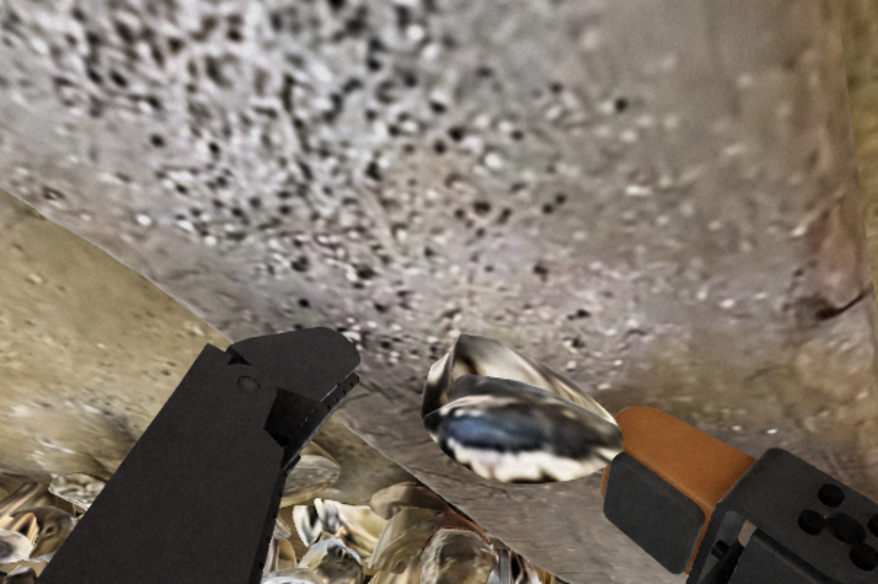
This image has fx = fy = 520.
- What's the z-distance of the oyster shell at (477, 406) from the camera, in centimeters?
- I'd say 11.9 cm.
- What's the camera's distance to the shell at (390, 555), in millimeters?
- I'd say 229 mm.
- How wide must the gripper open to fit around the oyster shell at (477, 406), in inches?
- I'd put it at 1.8 in.
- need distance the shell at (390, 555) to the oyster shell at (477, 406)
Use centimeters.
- About 14.5 cm, straight-line.
